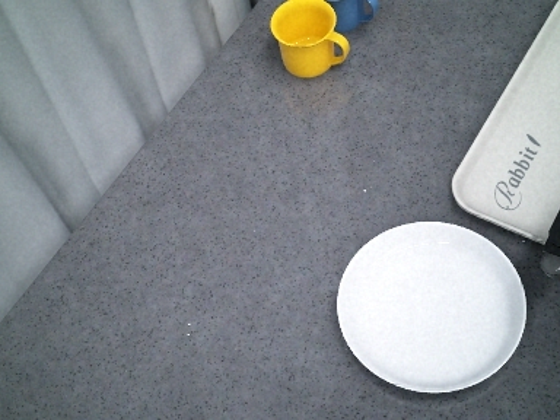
Input: What is the depth separation between the white plate at (409, 277) and point (356, 12), the farther of the two, in inches?
Output: Roughly 6.3 inches.
Input: camera to point (356, 180) distance pls
Use inches.
Output: Roughly 38.9 inches.
Input: How far off is the yellow mug at (315, 29) from whoever took this picture, in inches?
Output: Roughly 42.6 inches.
Input: Which object lies further away from the lens, point (148, 99) or point (101, 358)?
Output: Point (148, 99).
Input: Distance of the white plate at (409, 277) relative to the yellow mug at (315, 29), in inches?
Output: Roughly 13.6 inches.
Input: how far away is point (305, 394) from the camera in this shot
Use inches.
Output: Roughly 34.3 inches.
Input: Tell me the distance from the viewpoint to point (553, 255). Use inches.
Output: Roughly 30.8 inches.
Input: i need the depth for point (289, 204)
Use inches.
Output: Roughly 38.7 inches.
